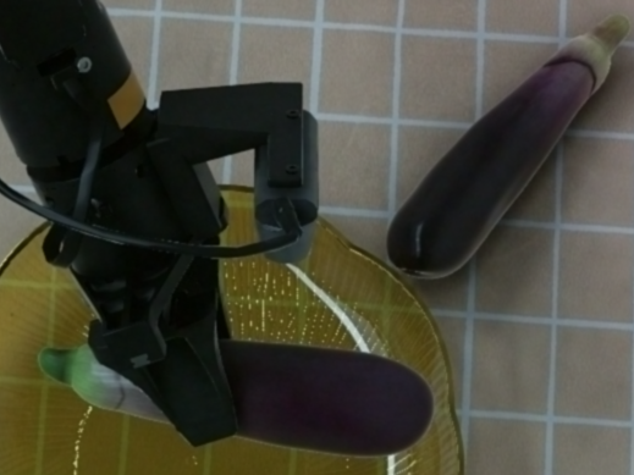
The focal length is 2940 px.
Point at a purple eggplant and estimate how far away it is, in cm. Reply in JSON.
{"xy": [271, 384], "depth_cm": 123.7}
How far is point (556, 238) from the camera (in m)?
1.410
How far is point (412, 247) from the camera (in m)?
1.368
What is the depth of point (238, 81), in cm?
143.7
